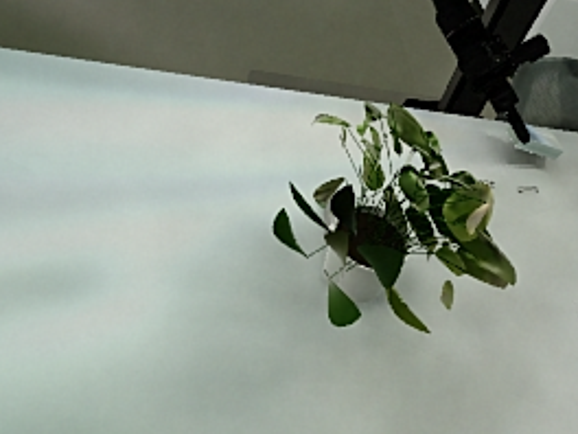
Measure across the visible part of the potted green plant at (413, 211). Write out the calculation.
Physical span ≈ 21.2 cm
Edge pixels: (324, 238), (490, 189)
Apparent span = sqrt((490 - 324)^2 + (238 - 189)^2) = 173 px
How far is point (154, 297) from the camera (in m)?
0.713
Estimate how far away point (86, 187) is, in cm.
81.9
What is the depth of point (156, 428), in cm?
59.6
